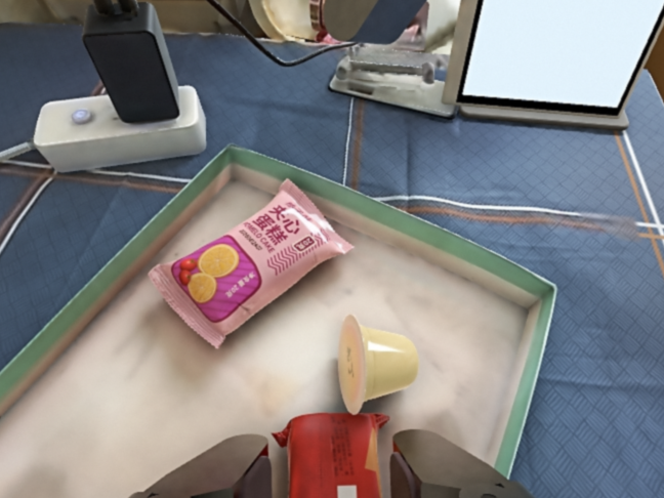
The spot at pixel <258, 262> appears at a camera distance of 23 cm.
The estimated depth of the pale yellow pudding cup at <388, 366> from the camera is 19 cm.
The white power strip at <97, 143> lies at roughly 30 cm from the camera.
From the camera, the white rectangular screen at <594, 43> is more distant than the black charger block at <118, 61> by 4 cm.
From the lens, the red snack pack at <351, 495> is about 18 cm away.
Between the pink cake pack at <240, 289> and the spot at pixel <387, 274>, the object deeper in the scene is the spot at pixel <387, 274>.
